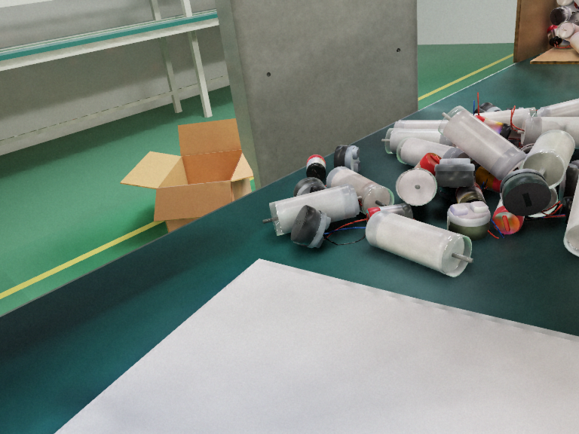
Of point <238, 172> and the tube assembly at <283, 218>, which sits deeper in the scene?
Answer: point <238, 172>
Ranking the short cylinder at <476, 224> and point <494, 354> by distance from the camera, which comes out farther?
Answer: short cylinder at <476, 224>
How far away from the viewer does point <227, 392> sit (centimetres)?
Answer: 18.0
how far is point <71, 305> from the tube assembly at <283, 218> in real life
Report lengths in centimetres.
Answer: 12.6
